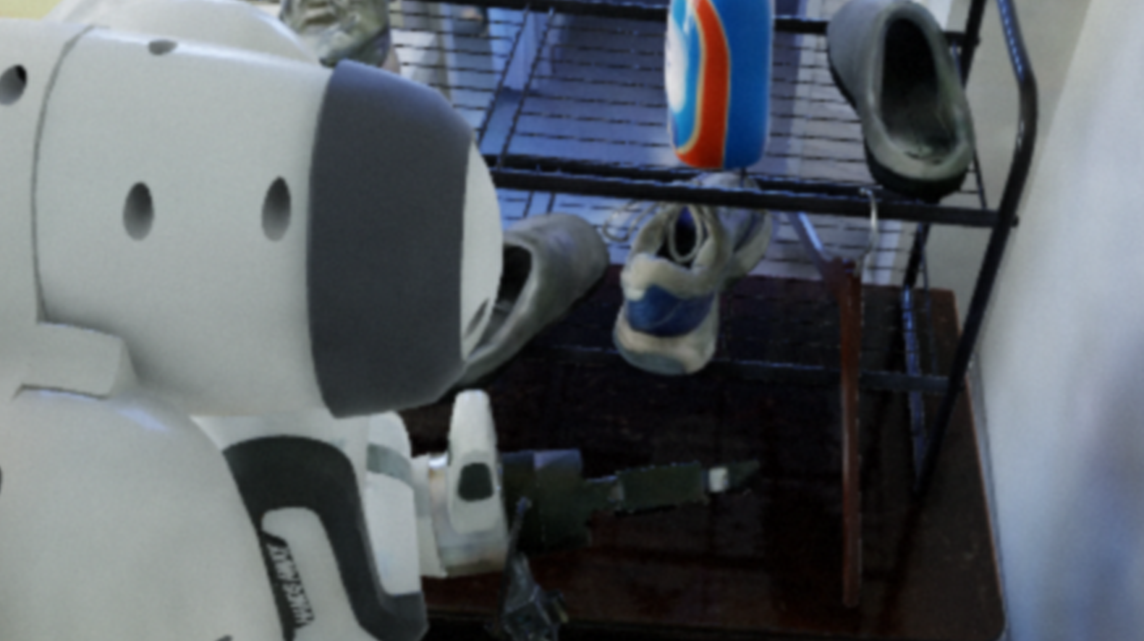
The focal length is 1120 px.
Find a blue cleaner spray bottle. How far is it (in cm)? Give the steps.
Pixel: (713, 87)
Opposite edges: (670, 14), (772, 19)
Span in the image = √((772 - 670)² + (19 - 14)²) = 102 px
Actual span ≈ 7.3 cm
Depth = focal length × actual span / span in the image = 1120 × 7.3 / 102 = 80.2 cm
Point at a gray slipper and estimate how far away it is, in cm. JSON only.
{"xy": [896, 37], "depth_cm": 98.4}
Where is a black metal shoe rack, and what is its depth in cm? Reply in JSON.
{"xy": [951, 388], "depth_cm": 97.0}
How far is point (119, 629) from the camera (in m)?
0.260
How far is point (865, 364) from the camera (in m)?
1.194
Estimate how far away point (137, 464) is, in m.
0.267
